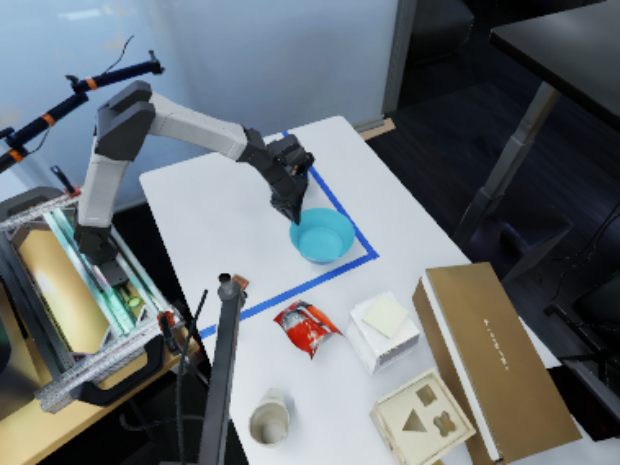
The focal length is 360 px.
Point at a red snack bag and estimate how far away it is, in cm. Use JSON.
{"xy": [306, 333], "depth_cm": 84.1}
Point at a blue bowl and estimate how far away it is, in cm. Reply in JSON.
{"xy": [329, 228], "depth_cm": 105.3}
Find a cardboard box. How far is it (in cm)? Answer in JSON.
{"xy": [470, 367], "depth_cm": 75.3}
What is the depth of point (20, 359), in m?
0.696
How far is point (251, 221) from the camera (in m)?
1.098
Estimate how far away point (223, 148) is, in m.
0.749
